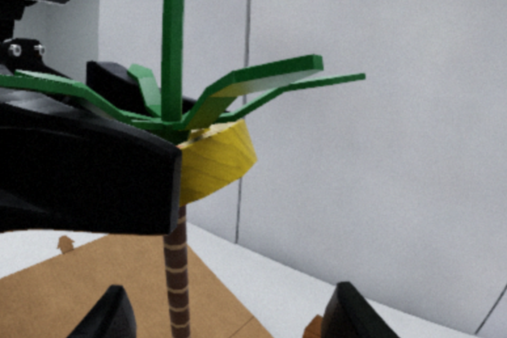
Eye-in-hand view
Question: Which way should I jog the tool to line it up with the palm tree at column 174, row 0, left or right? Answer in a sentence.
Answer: Relative to the end effector, the palm tree at column 174, row 0 falls on the left.

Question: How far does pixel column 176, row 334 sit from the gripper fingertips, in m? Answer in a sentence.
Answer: The distance separating pixel column 176, row 334 from the fingertips is 0.058 m.

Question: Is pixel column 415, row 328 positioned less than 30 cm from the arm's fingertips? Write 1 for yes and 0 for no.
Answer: 0

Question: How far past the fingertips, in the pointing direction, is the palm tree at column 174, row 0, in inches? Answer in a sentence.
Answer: To be level with the palm tree at column 174, row 0, the gripper must still advance 1.3 in.

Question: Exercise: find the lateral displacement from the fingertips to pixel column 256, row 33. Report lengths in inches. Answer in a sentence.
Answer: For the fingers to line up with pixel column 256, row 33, the hand should shift 1.6 in right.

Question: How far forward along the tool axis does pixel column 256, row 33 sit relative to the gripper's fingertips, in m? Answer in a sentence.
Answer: The gripper's remaining advance to be level with pixel column 256, row 33 is 0.347 m.

